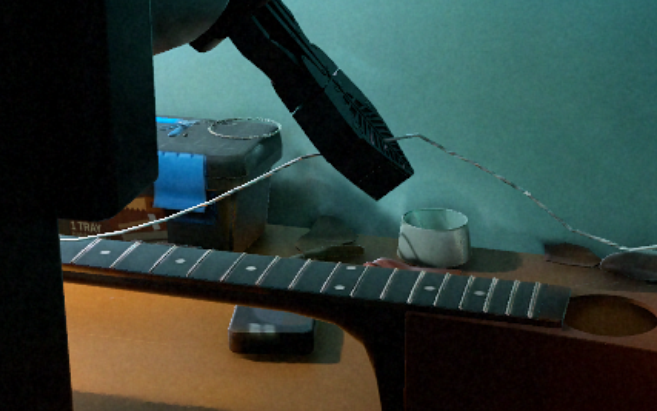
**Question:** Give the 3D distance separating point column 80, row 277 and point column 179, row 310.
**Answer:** 6.6 in

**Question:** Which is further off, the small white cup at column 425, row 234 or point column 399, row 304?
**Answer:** the small white cup at column 425, row 234

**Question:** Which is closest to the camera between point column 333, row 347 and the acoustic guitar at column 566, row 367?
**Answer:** the acoustic guitar at column 566, row 367

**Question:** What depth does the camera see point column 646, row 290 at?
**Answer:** 40.6 in

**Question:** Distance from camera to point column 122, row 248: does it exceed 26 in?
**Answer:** yes

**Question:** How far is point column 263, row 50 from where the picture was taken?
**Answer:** 28.7 in

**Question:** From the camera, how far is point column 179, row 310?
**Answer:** 39.4 in

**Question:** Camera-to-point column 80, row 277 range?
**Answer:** 33.2 in

